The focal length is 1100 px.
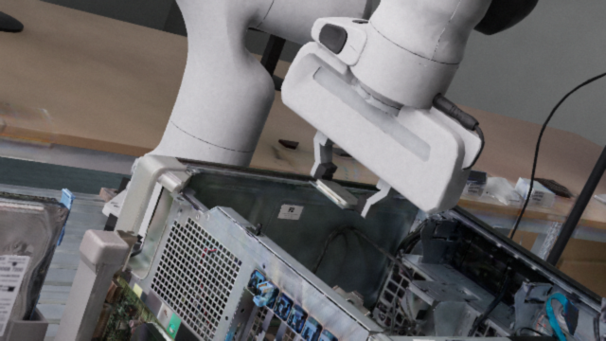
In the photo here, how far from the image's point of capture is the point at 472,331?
48.07 inches

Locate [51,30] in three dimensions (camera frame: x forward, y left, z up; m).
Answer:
(2.672, 0.612, 0.340)

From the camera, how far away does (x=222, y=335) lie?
981 mm

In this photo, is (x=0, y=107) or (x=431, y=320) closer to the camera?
(x=431, y=320)

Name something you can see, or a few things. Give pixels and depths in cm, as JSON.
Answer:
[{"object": "silver cpu", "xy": [336, 190], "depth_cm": 101.7}, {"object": "grey parts holder", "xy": [86, 282], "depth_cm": 91.2}]

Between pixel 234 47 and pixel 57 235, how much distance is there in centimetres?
40.0

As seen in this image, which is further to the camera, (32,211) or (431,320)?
(431,320)

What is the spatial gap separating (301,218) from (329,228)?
1.90 inches

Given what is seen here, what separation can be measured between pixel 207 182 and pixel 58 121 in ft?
2.992

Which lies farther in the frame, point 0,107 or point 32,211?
point 0,107

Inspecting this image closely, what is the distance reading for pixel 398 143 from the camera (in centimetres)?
95.8

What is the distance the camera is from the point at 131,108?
2253 mm

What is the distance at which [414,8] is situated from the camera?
907 millimetres

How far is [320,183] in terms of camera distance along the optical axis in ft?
3.328

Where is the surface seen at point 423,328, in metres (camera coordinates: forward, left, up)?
(1.290, -0.142, -0.185)

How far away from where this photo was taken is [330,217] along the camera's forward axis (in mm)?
1268

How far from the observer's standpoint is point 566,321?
1120mm

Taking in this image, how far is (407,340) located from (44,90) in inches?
56.04
